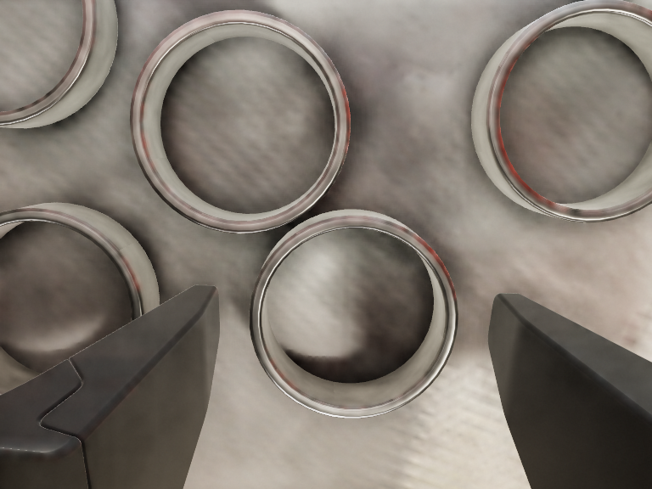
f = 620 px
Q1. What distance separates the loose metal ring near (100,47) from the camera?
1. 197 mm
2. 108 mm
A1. 2. 108 mm

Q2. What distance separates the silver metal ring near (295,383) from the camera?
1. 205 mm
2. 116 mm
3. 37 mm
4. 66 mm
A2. 2. 116 mm

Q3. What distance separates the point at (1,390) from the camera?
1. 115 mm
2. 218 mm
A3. 1. 115 mm

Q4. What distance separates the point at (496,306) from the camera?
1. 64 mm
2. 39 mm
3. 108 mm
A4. 3. 108 mm

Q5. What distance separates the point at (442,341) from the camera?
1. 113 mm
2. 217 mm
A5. 1. 113 mm

